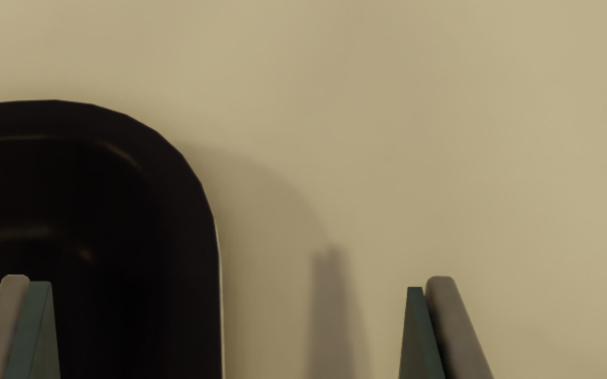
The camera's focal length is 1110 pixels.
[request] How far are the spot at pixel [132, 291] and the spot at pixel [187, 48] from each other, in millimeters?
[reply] approx 71 mm
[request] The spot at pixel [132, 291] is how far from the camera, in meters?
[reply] Around 0.212 m.
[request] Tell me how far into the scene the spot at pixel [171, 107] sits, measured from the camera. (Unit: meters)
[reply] Somewhere near 0.250 m.
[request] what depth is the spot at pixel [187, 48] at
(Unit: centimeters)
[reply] 25.9 cm, roughly.
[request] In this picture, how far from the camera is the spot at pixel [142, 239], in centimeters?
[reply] Roughly 21.3 cm from the viewpoint.
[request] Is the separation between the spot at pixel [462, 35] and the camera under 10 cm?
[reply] no
